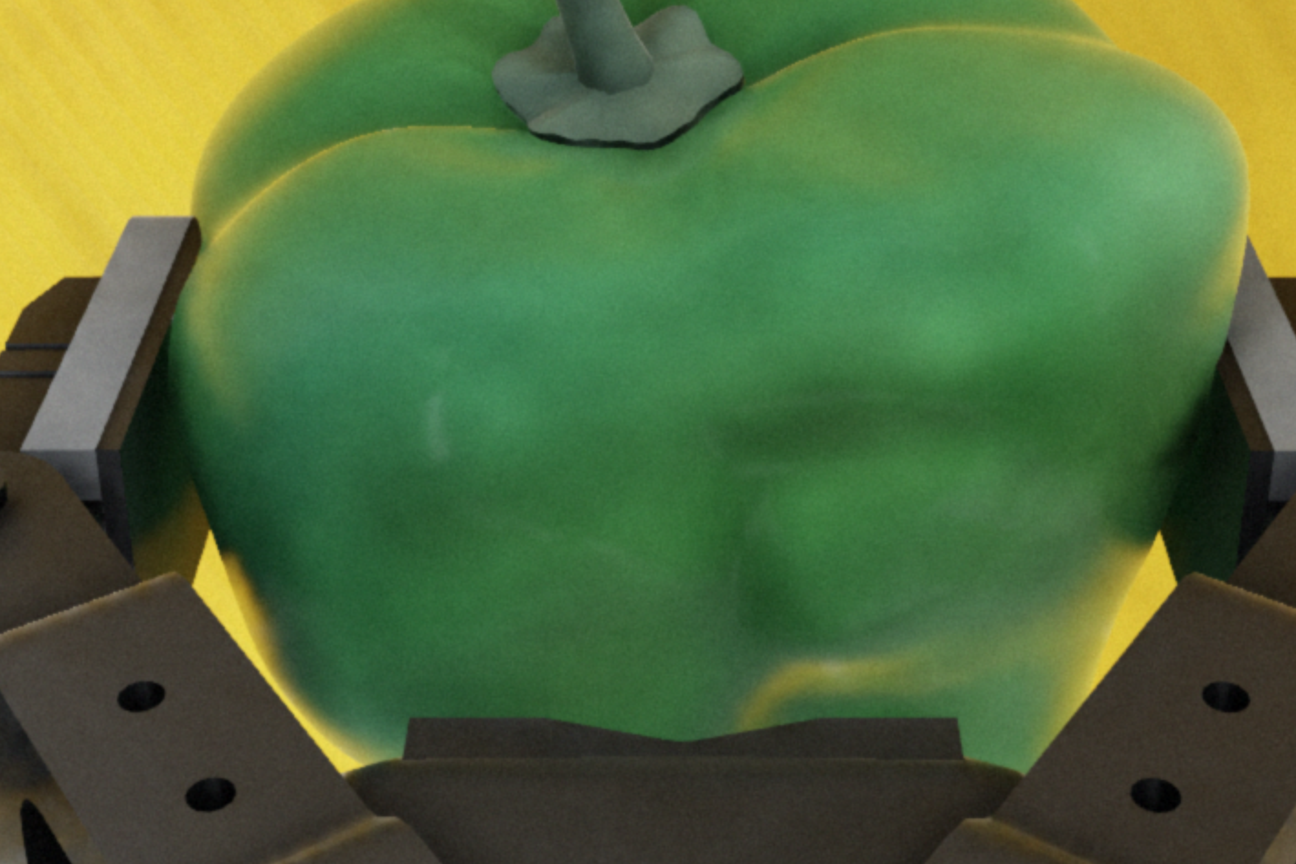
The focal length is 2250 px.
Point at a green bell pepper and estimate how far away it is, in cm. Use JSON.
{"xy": [781, 295], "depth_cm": 14.2}
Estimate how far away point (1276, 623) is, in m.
0.124
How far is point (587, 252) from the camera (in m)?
0.145
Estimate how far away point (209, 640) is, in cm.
12.3
